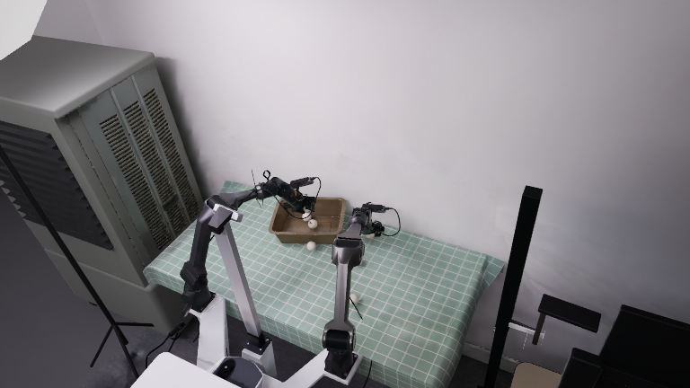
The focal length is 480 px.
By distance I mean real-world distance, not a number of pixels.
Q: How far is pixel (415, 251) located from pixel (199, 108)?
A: 3.8 feet
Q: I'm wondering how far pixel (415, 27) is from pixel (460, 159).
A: 1.6 feet
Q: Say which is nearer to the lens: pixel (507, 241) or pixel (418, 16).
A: pixel (418, 16)
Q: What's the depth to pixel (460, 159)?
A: 5.5 feet
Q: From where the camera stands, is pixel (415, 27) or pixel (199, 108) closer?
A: pixel (415, 27)
